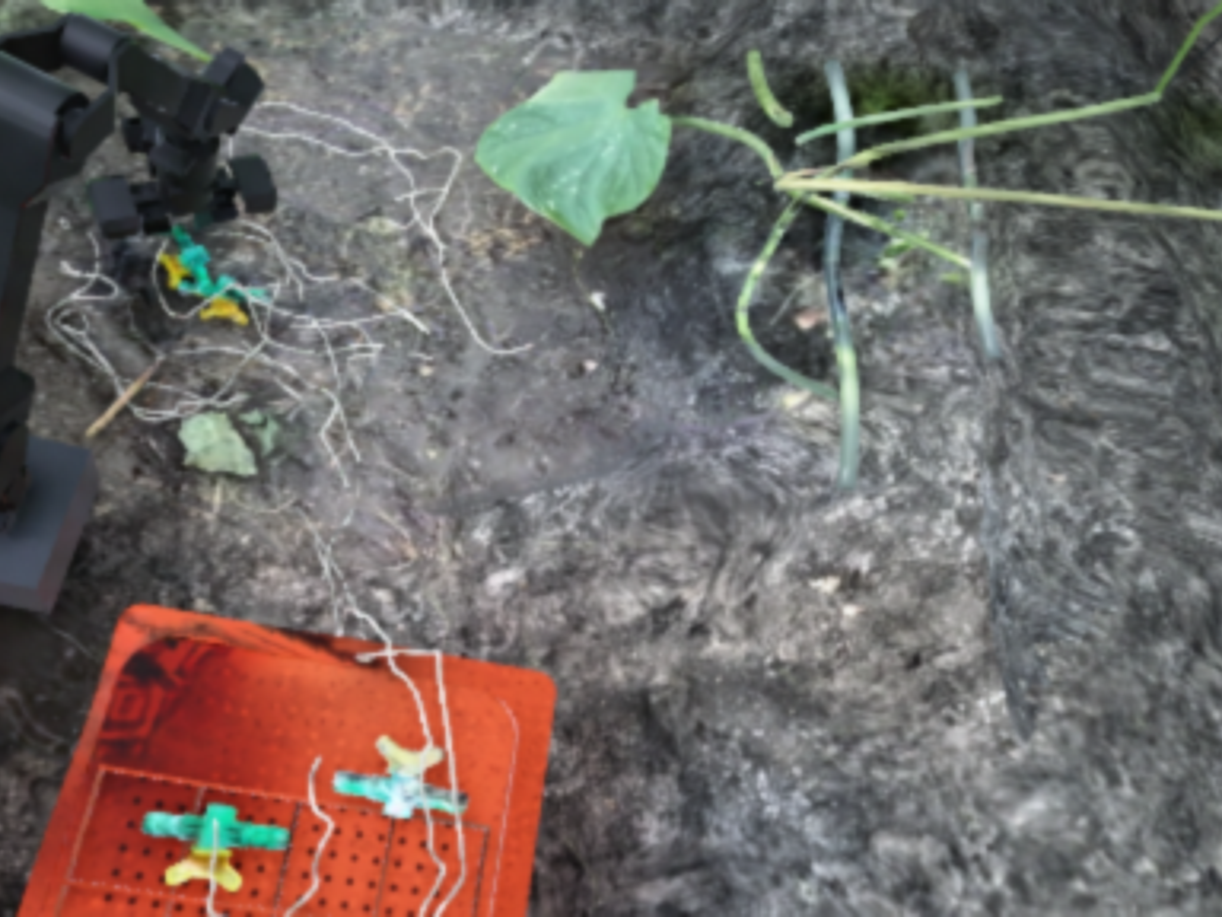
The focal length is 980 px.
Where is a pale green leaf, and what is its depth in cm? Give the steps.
Position in the image: (221, 447)
Edge pixels: (181, 437), (244, 445)
Size in pixels = √((244 − 181)² + (445 − 437)²) = 64 px
True size ≈ 6.7 cm
Distance from the camera = focal length × true size / size in pixels = 980 × 6.7 / 64 = 102.6 cm
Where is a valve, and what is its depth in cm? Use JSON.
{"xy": [405, 784], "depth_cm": 72.6}
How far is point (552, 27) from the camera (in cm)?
133.8
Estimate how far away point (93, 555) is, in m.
0.994
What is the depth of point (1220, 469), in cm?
105.8
